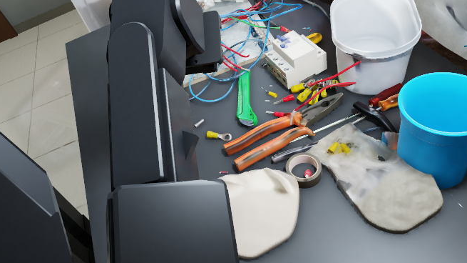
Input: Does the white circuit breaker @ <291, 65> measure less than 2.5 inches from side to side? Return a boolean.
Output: False
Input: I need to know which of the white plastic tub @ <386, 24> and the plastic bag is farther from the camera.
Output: It's the white plastic tub.
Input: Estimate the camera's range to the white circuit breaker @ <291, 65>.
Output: Estimated at 26.8 inches.
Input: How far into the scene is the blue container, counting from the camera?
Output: 17.4 inches from the camera.
